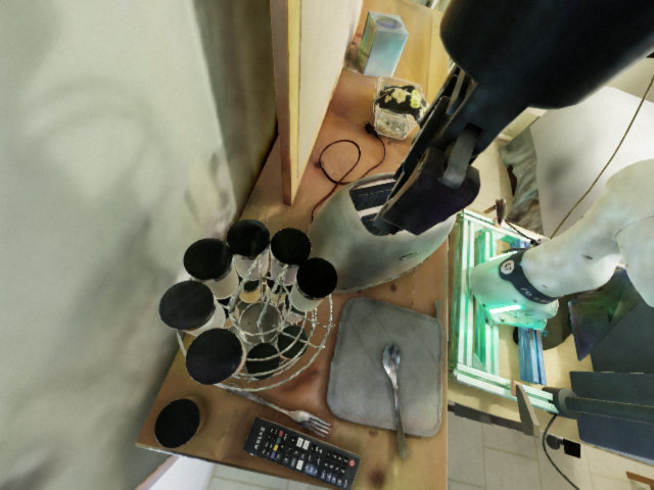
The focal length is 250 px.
Please report the distance between the lens and the black remote control at pixel (328, 464). (Unit: mm) Number only.
366
How far off is the point at (42, 238) from whoever took this picture in mm? Number only.
172
Need depth of the grey mat at pixel (360, 400) from the camera. (Unit: mm) Number only.
420
Estimate the camera's range to the fork at pixel (301, 418). (Unit: mm) Number only.
403
